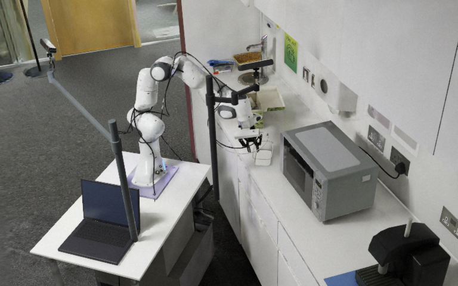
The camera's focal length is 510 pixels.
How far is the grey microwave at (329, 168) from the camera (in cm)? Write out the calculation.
Real size ≈ 49.7 cm
Opposite edges: (298, 128), (361, 209)
Apparent size = √((361 - 298)² + (209 - 128)²) = 103 px
Distance = focal length · real size / apparent size = 510 · 49.7 / 103 = 246.1 cm
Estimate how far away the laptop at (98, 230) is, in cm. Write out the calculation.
Real size ≈ 37.4 cm
Opposite edges: (92, 259), (110, 183)
Apparent size = √((110 - 92)² + (259 - 183)²) = 78 px
Distance = focal length · real size / apparent size = 510 · 37.4 / 78 = 244.5 cm
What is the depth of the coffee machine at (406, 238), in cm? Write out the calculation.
Real size ≈ 25.0 cm
Opposite edges: (378, 269), (422, 222)
Apparent size = √((422 - 378)² + (269 - 222)²) = 64 px
Distance = focal length · real size / apparent size = 510 · 25.0 / 64 = 199.2 cm
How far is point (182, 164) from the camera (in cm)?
301.7
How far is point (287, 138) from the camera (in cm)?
247.2
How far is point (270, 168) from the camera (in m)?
2.71
